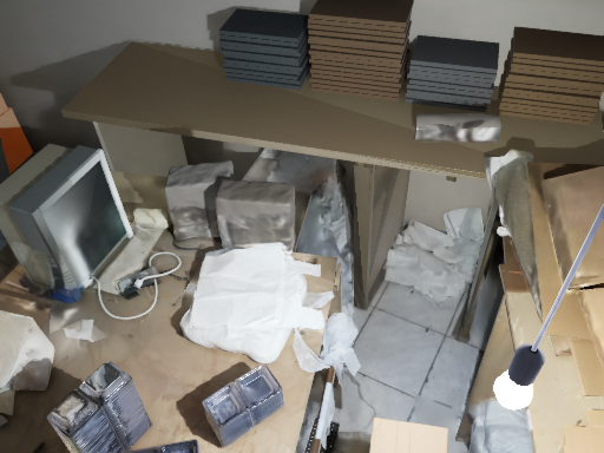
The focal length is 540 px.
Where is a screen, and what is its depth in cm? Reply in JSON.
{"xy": [67, 235], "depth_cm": 187.9}
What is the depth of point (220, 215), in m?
1.932
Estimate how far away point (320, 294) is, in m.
1.944
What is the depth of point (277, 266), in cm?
195.8
